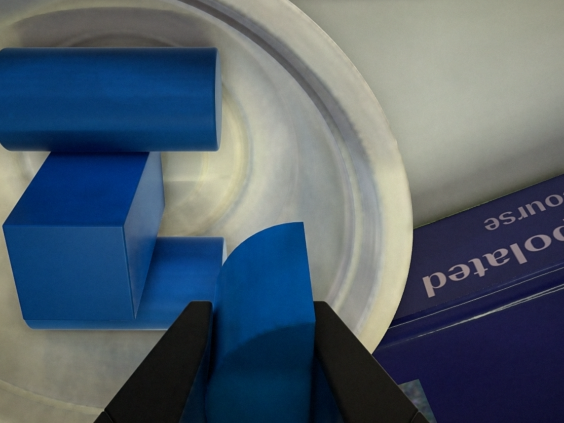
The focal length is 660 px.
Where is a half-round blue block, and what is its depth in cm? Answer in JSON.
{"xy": [269, 283], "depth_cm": 11.1}
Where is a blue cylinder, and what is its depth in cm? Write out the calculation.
Pixel: (37, 84)
Edges: (104, 47), (104, 151)
Span in pixels = 151 - 47 = 104 px
Physical span ≈ 2.8 cm
Distance from the camera = focal length · physical span / span in pixels = 660 · 2.8 / 104 = 17.8 cm
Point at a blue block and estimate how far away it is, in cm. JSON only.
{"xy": [94, 218], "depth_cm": 15.8}
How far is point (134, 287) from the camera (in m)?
0.169
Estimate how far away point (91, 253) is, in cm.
16.0
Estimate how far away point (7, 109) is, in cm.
17.3
